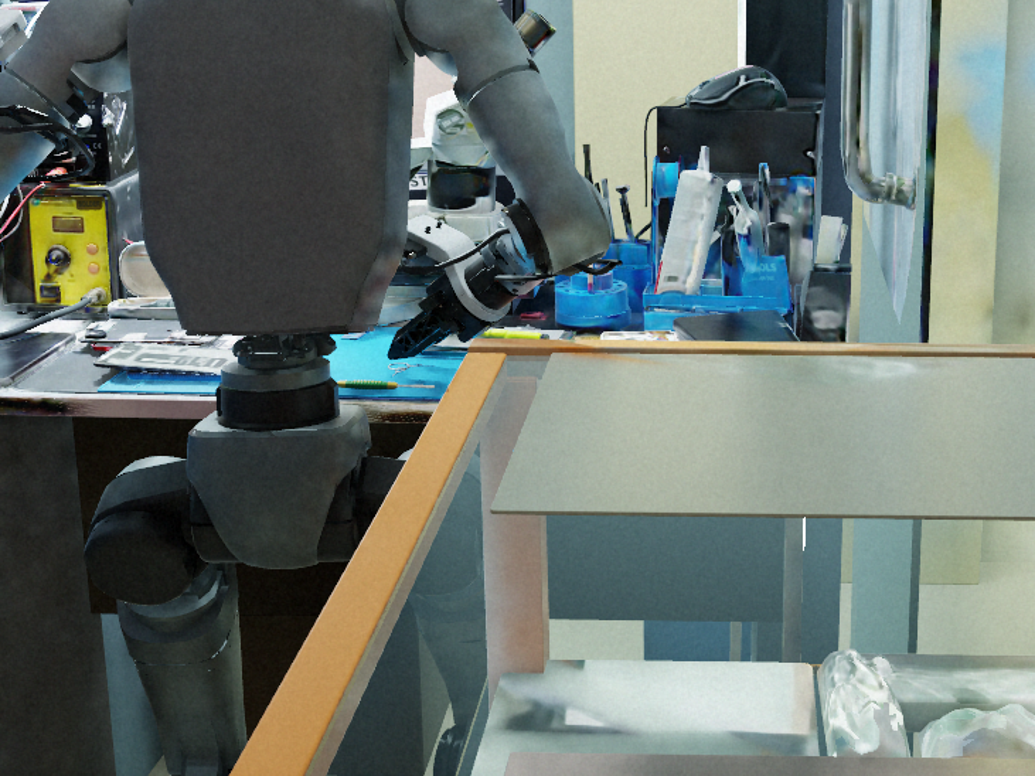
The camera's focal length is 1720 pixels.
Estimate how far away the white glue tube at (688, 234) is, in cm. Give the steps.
True size ≈ 13.9 cm
Endpoints: (673, 305), (703, 171)
Size in the image = √((703 - 673)² + (305 - 171)²) = 137 px
Depth = focal length · true size / size in the image = 1720 · 13.9 / 137 = 174.5 cm
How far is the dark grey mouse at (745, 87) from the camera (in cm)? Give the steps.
True size ≈ 9.2 cm
Endpoints: (695, 87), (782, 87)
Size in the image = 782 - 695 = 87 px
Depth = focal length · true size / size in the image = 1720 · 9.2 / 87 = 181.9 cm
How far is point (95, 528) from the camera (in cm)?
138.4
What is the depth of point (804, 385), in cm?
112.2
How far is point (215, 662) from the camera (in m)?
1.49
